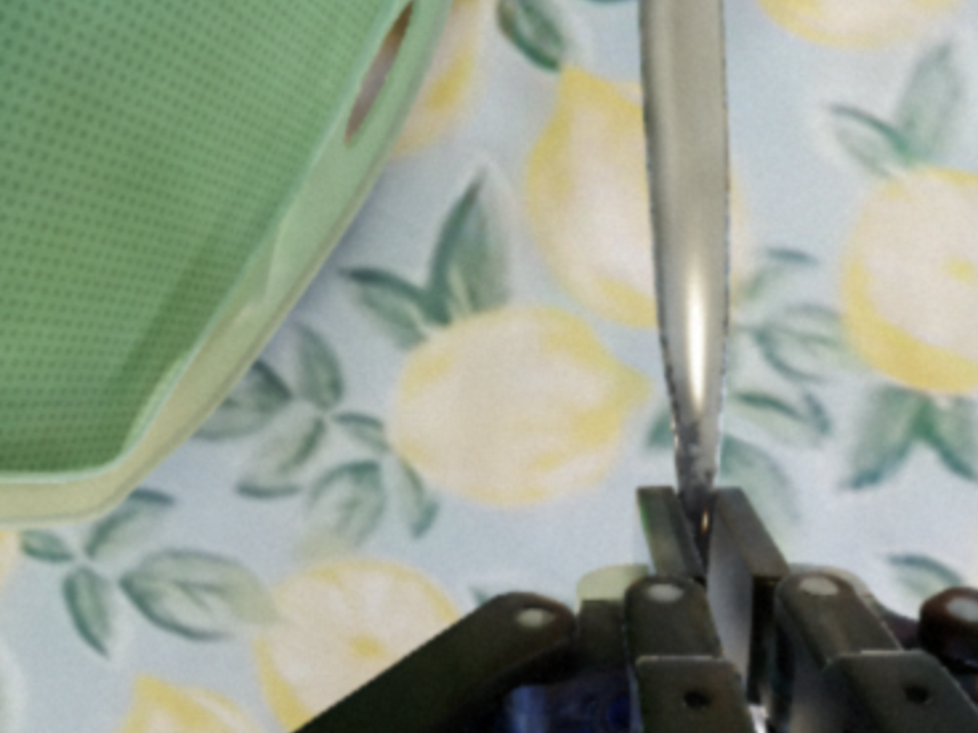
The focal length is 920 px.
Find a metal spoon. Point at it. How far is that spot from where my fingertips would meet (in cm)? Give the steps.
Where the fingertips would meet: pixel (685, 536), depth ≈ 17.4 cm
Metal spoon: pixel (700, 243), depth ≈ 16.4 cm
Ahead = object depth - fingertip depth = 16.4 - 17.4 = -1.0 cm
Right of the fingertips ≈ 0.1 cm
Down from the fingertips ≈ -5.4 cm
Total distance = √(ahead² + right² + down²) = √((-1.0)² + 0.1² + (-5.4)²) = 5.5 cm
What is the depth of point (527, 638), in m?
0.116
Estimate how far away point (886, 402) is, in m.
0.309
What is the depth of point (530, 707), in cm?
11.6
